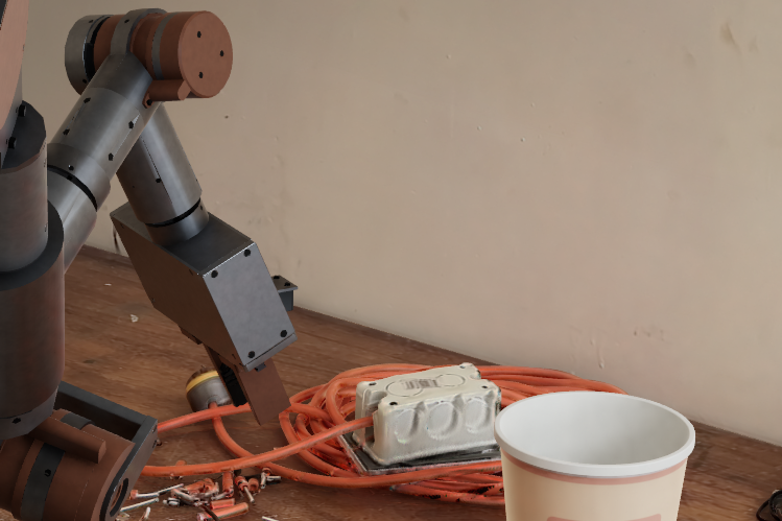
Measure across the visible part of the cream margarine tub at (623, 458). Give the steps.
Physical size ≈ 11.6 cm
Edge pixels: (505, 505), (678, 505)
Size in the image = 678 - 505 = 173 px
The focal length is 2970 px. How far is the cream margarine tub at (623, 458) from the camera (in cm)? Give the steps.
Distance from the camera = focal length × physical size / size in the image = 2970 × 11.6 / 173 = 199.1 cm
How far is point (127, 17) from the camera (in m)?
1.91
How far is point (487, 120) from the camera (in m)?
2.42
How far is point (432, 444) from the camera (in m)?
2.18
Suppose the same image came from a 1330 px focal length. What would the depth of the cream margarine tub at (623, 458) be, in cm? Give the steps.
Distance from the camera = focal length × physical size / size in the image = 1330 × 11.6 / 173 = 89.2 cm
